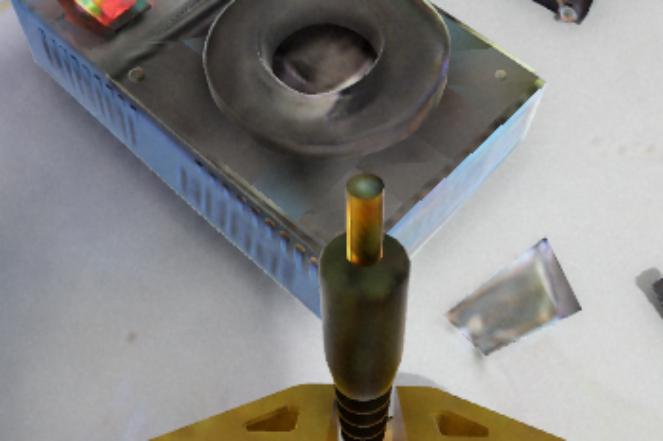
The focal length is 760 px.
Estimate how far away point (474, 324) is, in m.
0.233
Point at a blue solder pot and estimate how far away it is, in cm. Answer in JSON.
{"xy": [237, 67], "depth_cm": 21.3}
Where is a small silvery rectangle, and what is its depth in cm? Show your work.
Pixel: (501, 317)
Opposite edges: (471, 342), (564, 273)
Apparent size = √((564 - 471)² + (342 - 273)²) = 116 px
Real size ≈ 3.8 cm
Distance = focal length × real size / apparent size = 760 × 3.8 / 116 = 24.9 cm
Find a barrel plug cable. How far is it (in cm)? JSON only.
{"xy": [364, 292], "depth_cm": 6.9}
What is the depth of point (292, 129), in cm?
20.4
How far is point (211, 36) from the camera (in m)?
0.222
